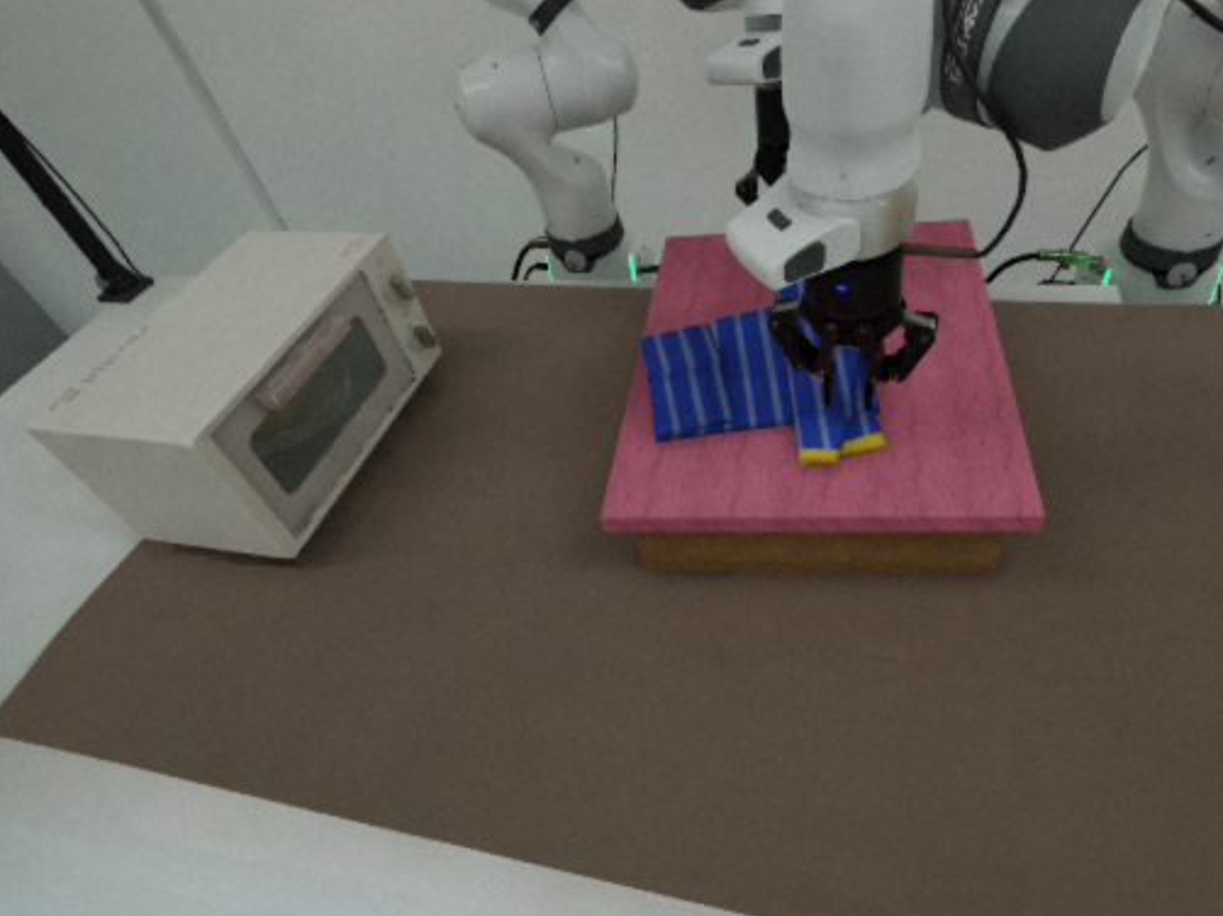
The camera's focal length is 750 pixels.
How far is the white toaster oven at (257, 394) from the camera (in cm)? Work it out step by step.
Physical size ~ 41.6 cm
Edge pixels: (129, 523), (396, 256)
Size in pixels = sqrt((396 - 129)**2 + (523 - 256)**2) = 378 px
Distance = focal length * physical size / size in pixels = 750 * 41.6 / 378 = 82.5 cm
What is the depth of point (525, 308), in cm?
111.7
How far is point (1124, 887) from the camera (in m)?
0.539
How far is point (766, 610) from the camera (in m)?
0.727
